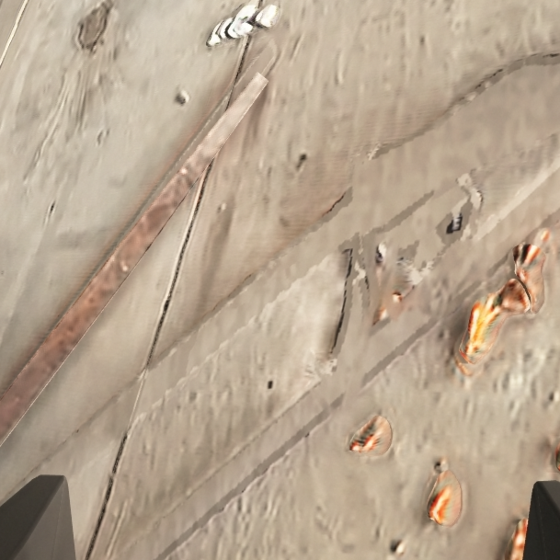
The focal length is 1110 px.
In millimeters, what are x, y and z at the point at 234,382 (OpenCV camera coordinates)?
(-15, 35, 384)

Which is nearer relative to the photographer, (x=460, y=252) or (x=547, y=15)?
(x=460, y=252)

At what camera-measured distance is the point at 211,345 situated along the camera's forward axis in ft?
1.315

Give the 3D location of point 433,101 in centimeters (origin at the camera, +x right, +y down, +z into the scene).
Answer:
(5.4, -6.3, 39.1)

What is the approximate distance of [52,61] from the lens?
592 mm

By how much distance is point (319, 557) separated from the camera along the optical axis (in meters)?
0.327

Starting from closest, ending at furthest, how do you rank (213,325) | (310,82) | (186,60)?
(213,325) → (310,82) → (186,60)

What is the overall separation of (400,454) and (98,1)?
360 millimetres

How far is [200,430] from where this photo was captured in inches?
15.09

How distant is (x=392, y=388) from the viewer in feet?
1.115

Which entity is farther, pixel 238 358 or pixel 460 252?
pixel 238 358

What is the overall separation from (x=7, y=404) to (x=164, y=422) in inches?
3.12

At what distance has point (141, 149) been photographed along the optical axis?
49.5 cm

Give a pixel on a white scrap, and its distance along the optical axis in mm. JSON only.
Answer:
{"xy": [230, 29], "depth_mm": 486}

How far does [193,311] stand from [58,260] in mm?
101

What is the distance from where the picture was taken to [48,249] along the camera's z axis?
0.501m

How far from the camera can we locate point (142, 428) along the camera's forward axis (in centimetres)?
40.2

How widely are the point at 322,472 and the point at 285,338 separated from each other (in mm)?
55
